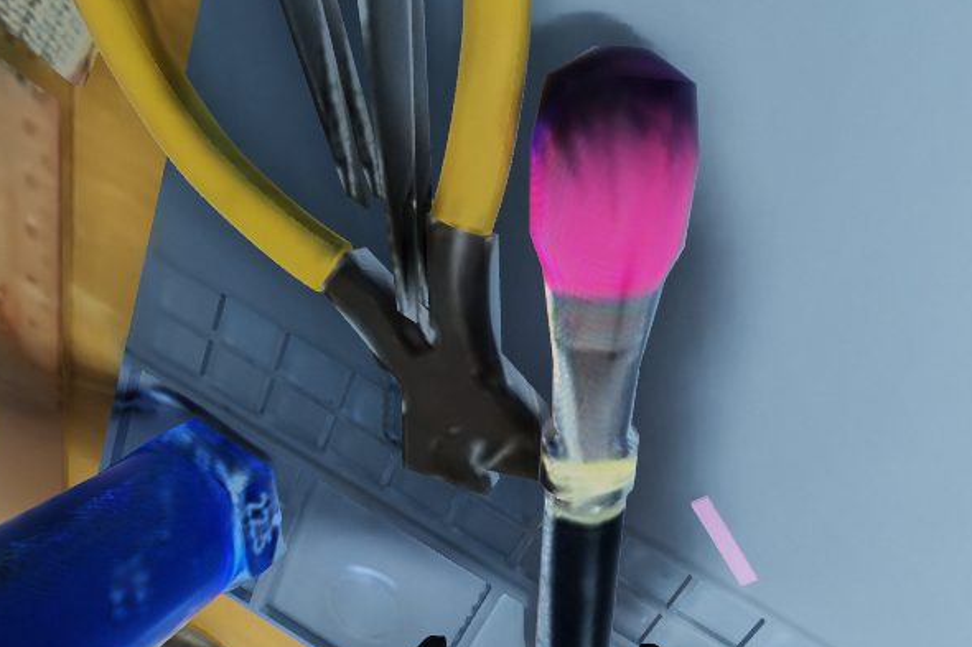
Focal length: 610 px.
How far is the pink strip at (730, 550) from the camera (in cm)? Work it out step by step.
Real span ≈ 1.8 cm
Endpoints: (698, 498), (750, 582)
Span in the image = √((750 - 698)² + (582 - 498)²) = 99 px
Distance from the camera = focal length × real span / span in the image = 610 × 1.8 / 99 = 11.1 cm
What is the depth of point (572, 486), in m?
0.093
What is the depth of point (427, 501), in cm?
12.3
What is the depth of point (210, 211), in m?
0.114
